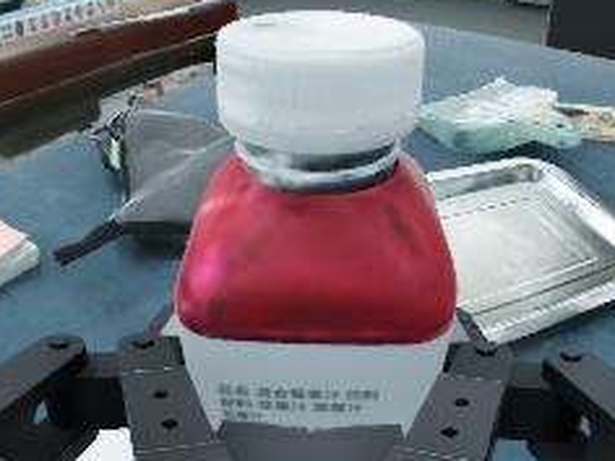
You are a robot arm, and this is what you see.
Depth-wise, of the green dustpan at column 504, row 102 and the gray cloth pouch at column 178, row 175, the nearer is the gray cloth pouch.
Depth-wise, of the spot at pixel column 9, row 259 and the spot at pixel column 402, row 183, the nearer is the spot at pixel column 402, row 183.
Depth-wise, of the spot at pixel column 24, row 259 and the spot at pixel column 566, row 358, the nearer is the spot at pixel column 566, row 358.
